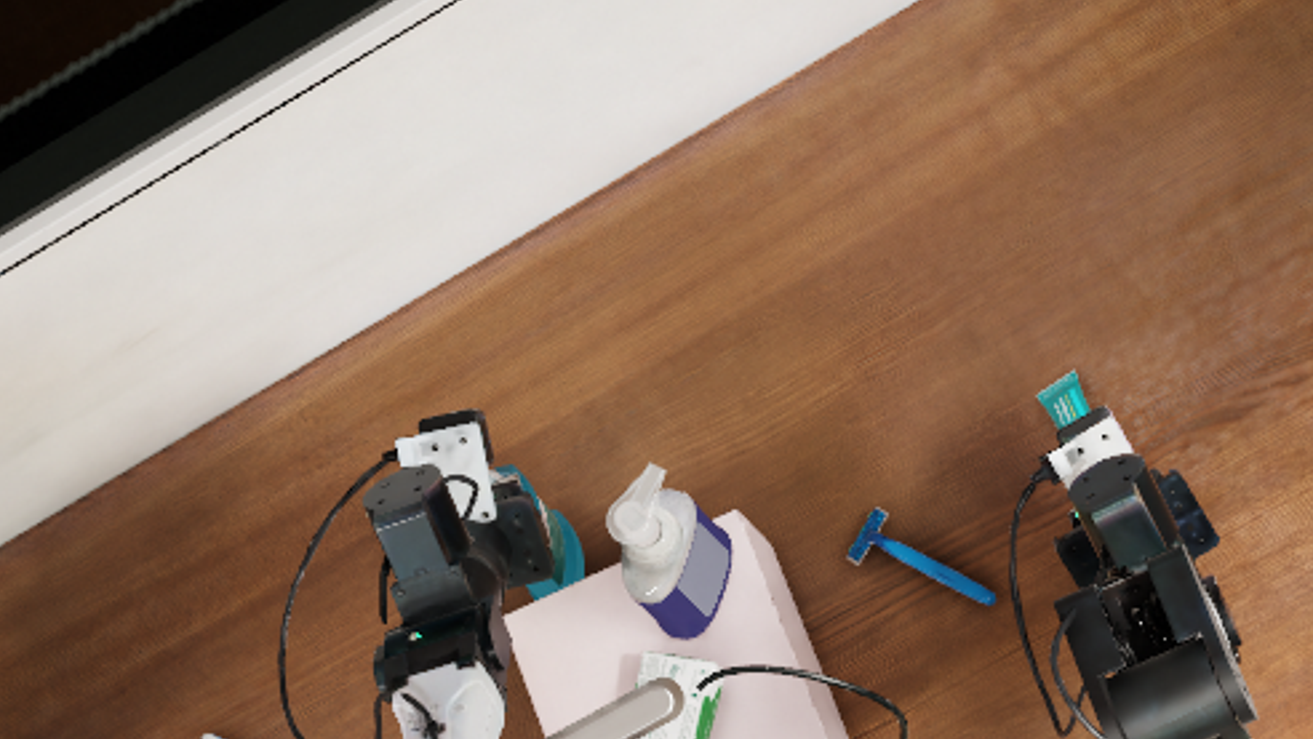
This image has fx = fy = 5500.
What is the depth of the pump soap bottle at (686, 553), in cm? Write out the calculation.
Actual span ≈ 8.0 cm
Edges: (651, 613), (709, 517)
Apparent span = √((709 − 651)² + (613 − 517)²) = 112 px
Depth = focal length × actual span / apparent span = 5500 × 8.0 / 112 = 392.9 cm
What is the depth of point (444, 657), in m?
3.647
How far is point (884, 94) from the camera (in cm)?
409.2
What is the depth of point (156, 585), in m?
4.121
